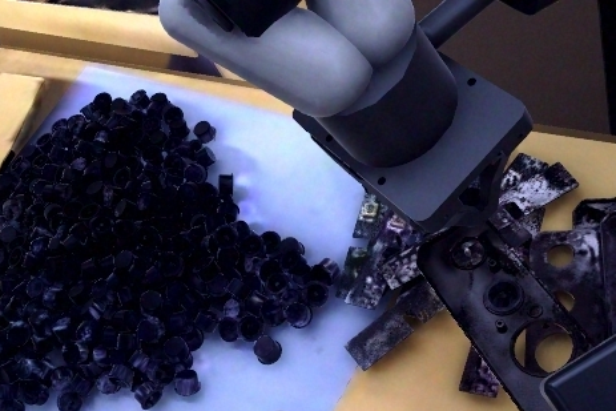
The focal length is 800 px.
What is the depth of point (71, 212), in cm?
70.7
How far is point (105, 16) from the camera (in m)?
0.834
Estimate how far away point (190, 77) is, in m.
0.821
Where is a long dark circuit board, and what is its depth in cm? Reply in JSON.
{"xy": [386, 327], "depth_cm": 56.7}
